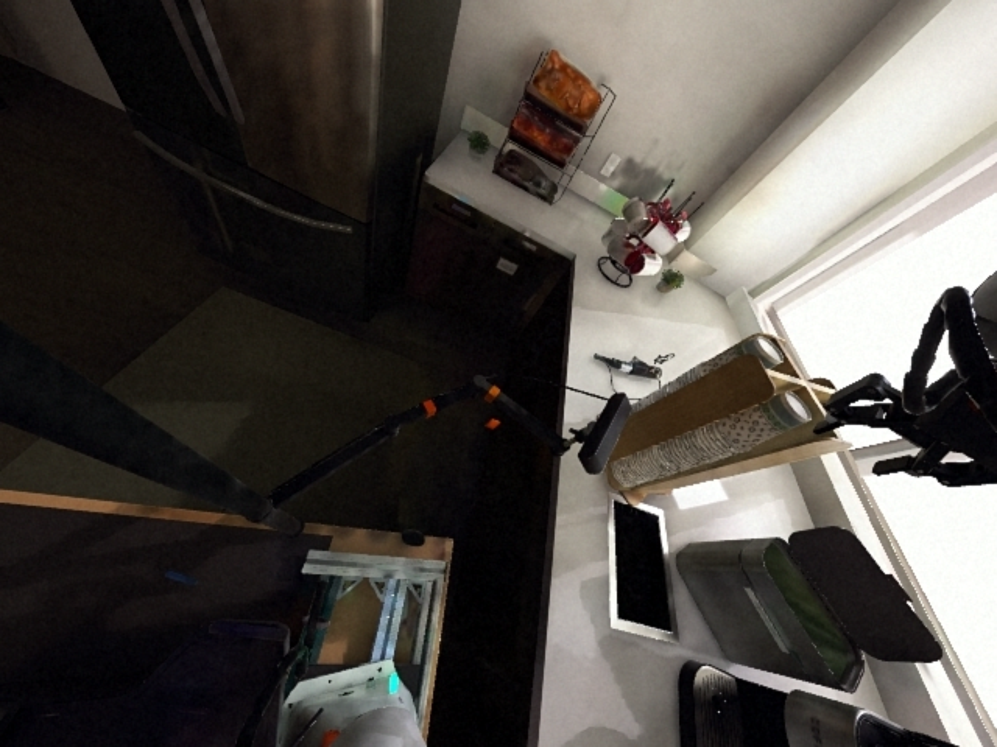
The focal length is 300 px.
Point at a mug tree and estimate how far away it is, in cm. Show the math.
Position in the image: (656, 232)
Endpoints: (621, 211), (669, 251)
Apparent size = sqrt((669 - 621)**2 + (251 - 211)**2) = 62 px
True size ~ 25.8 cm
Distance = focal length * true size / apparent size = 300 * 25.8 / 62 = 124.8 cm
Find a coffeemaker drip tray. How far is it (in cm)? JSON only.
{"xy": [714, 715], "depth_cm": 60.2}
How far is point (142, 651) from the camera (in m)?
0.470
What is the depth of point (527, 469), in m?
1.014
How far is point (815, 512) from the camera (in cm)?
107.3
